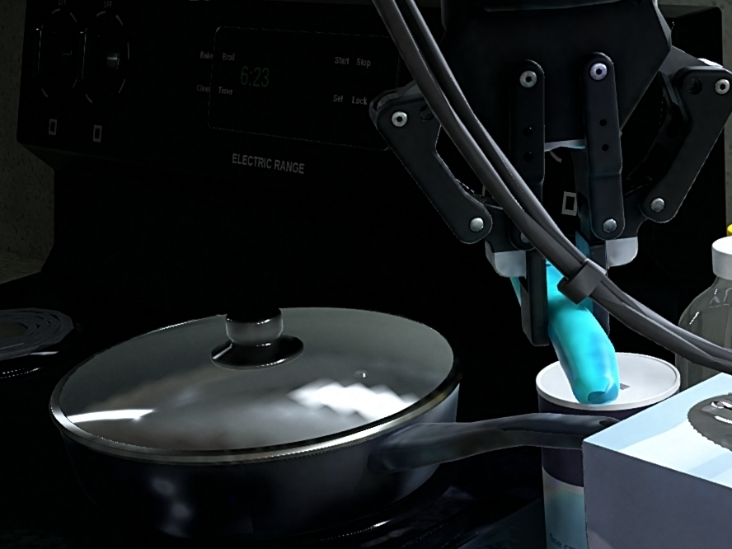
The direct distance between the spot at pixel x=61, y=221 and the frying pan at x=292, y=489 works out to 0.7 m.
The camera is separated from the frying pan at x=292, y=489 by 0.9 m.
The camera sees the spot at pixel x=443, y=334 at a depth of 1.1 m.
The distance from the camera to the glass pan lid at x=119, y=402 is 1.0 m.
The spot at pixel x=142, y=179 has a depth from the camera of 1.5 m.
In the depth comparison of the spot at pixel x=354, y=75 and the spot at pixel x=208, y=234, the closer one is the spot at pixel x=354, y=75.
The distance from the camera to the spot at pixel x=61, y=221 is 1.6 m.
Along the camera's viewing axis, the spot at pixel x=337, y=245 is 1.3 m out.
